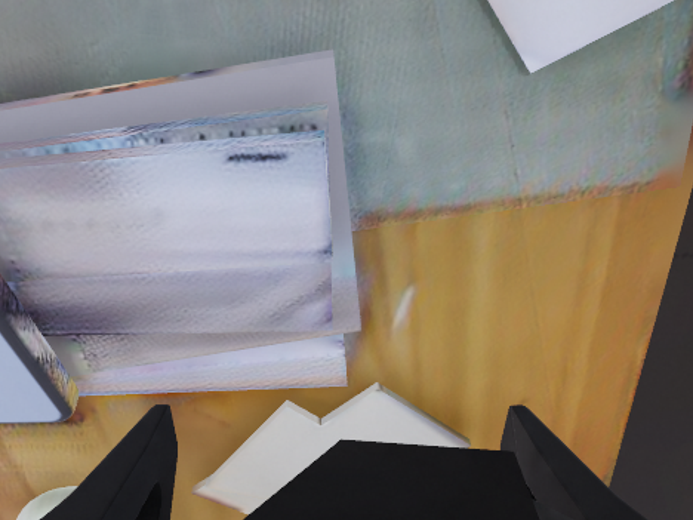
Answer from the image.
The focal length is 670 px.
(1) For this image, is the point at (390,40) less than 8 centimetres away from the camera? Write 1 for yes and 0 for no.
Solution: 0
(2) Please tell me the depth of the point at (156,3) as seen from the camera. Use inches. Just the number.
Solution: 5.5
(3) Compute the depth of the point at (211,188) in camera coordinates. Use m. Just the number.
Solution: 0.138
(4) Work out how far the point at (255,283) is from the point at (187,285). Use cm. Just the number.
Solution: 1.6
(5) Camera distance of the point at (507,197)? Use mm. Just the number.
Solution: 168
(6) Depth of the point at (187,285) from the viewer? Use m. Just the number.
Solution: 0.158
